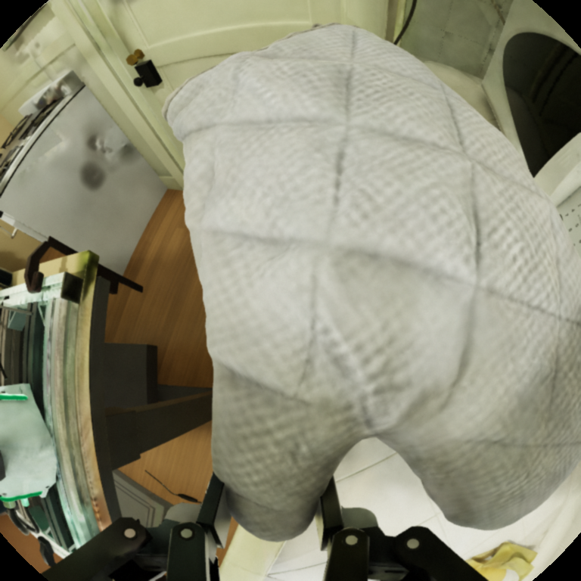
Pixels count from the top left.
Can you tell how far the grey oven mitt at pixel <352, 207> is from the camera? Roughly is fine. Roughly 7 centimeters
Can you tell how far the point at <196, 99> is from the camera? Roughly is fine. Roughly 10 centimeters
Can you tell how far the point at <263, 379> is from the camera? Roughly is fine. Roughly 8 centimeters
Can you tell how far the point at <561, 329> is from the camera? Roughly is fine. Roughly 6 centimeters
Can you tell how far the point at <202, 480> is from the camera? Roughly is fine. Roughly 101 centimeters
